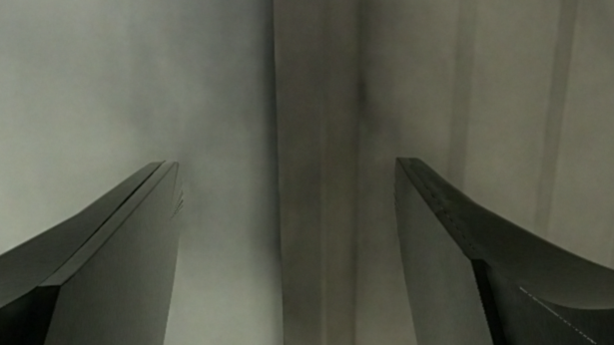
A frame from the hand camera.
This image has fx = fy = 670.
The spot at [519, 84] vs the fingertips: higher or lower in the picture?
Higher
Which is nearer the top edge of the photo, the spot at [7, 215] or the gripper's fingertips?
The gripper's fingertips
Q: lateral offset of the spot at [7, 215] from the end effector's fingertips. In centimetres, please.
Left by 7.0cm
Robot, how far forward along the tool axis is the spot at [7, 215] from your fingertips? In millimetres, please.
6mm
